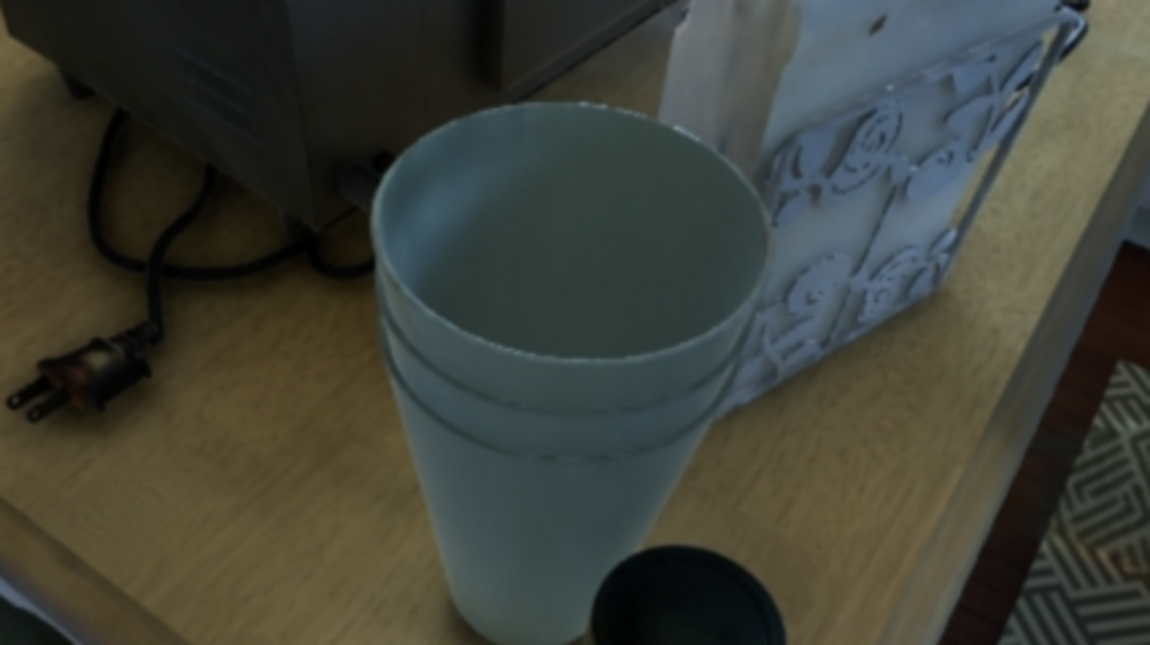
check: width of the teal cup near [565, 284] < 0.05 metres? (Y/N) N
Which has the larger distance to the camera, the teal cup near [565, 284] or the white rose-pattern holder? the white rose-pattern holder
